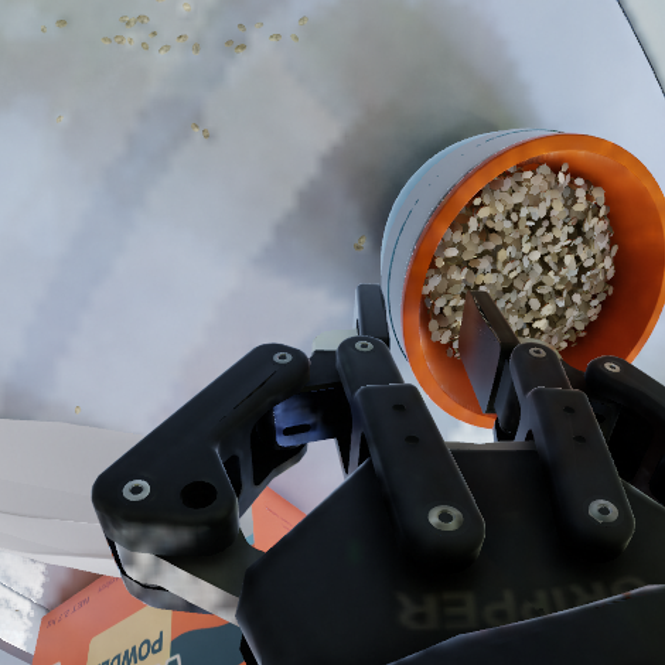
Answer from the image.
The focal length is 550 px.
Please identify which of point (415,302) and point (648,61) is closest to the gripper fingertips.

point (415,302)

